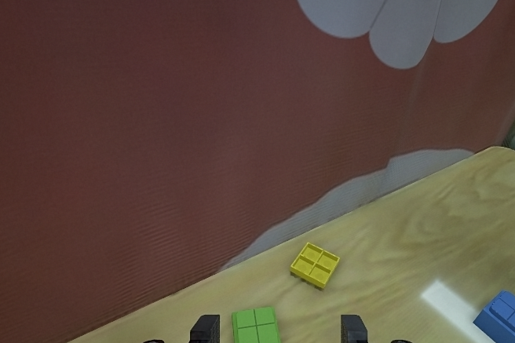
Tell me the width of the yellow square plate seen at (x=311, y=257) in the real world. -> 3.2 cm
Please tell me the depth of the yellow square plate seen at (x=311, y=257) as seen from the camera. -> 31.3 cm
